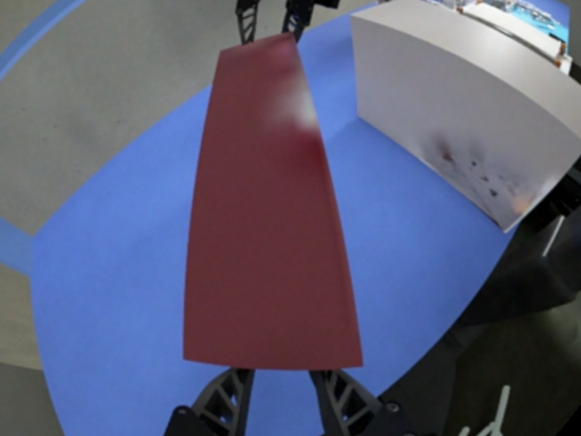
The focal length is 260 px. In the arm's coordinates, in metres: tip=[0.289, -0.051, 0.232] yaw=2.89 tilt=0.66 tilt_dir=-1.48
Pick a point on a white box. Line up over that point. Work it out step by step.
White box: at (426, 95)
Spot straight below the gripper: (312, 349)
Offset right in the picture ≈ 0.164 m
Offset up in the picture ≈ 0.241 m
Picture right, in the arm's axes = (cos(yaw), sin(yaw)) = (cos(2.89), sin(2.89)) = (-0.969, 0.249)
Picture up, in the arm's axes = (-sin(yaw), cos(yaw)) = (-0.249, -0.969)
Move = offset right · picture right + offset up · picture up = 0.164 · (-0.969, 0.249) + 0.241 · (-0.249, -0.969) = (-0.219, -0.193) m
Target = tip + move = (0.289, -0.051) + (-0.219, -0.193) = (0.070, -0.244) m
Distance to move = √((-0.219)² + (-0.193)²) = 0.292 m
Lined up already (within 0.02 m)? 0.292 ≥ 0.02, so no
